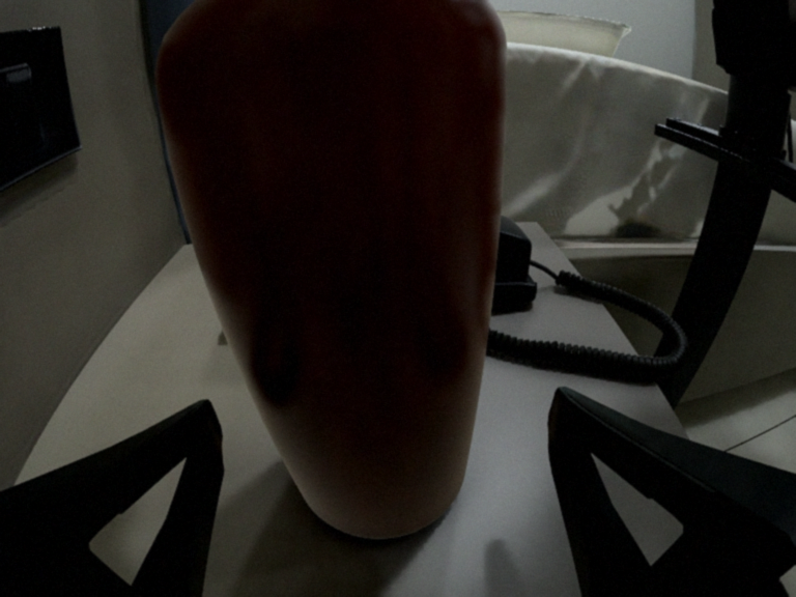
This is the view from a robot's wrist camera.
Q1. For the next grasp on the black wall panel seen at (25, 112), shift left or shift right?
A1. left

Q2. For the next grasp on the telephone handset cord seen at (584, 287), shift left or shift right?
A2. right

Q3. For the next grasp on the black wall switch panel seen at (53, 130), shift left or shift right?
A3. left

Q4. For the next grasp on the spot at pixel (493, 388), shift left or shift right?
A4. right

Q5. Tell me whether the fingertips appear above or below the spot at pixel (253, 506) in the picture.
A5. above

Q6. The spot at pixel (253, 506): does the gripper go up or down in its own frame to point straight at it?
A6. down

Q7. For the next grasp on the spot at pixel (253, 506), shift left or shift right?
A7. left

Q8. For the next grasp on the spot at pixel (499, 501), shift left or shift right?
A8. right

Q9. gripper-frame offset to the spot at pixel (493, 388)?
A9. 0.058 m to the right, then 0.050 m down, then 0.072 m forward

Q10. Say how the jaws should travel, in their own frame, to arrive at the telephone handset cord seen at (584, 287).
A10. 0.144 m to the right, then 0.027 m down, then 0.144 m forward

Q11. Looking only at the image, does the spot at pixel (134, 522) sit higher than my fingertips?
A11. no

